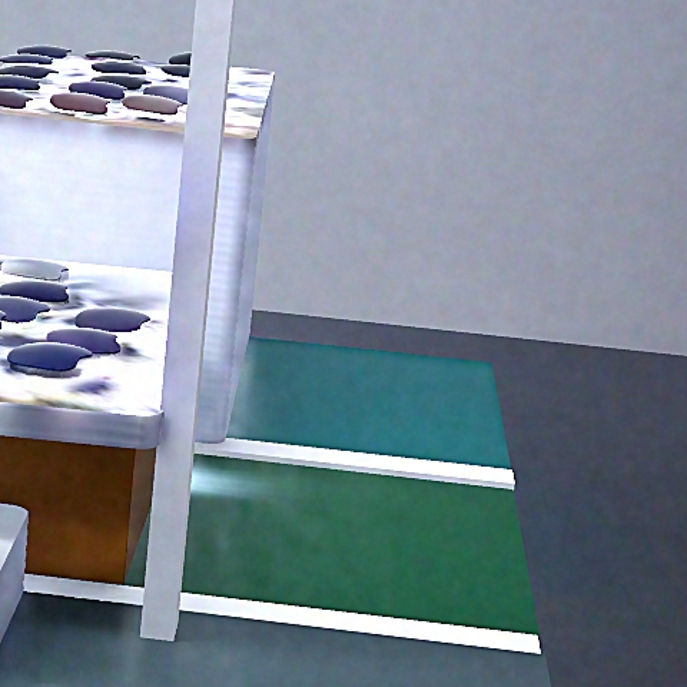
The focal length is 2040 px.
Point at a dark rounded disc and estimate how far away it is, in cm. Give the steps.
Position in the image: (43, 288)
Opposite edges: (0, 291), (65, 291)
Size in pixels = 65 - 0 = 65 px
Real size ≈ 6.2 cm
Distance = focal length · real size / size in pixels = 2040 · 6.2 / 65 = 194.6 cm
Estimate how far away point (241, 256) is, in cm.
212.4
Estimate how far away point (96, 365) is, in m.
1.73
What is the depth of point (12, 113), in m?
2.11
